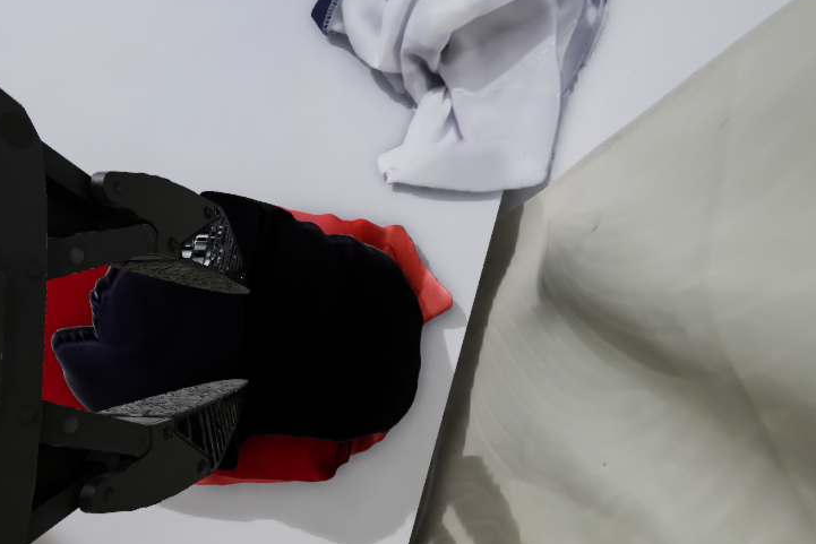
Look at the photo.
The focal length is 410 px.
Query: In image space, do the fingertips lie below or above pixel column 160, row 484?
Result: Above
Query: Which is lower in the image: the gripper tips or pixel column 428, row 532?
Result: Pixel column 428, row 532
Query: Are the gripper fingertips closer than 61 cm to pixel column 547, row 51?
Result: Yes
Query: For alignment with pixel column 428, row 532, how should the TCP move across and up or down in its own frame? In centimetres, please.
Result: Right by 8.8 cm and down by 14.8 cm
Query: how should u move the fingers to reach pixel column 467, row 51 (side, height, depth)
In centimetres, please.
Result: Right by 11.8 cm, up by 20.2 cm and forward by 9.9 cm
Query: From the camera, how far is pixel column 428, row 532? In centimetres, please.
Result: About 30.7 cm
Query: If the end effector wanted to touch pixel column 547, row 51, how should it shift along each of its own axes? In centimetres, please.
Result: Right by 17.4 cm, up by 20.2 cm and forward by 10.5 cm
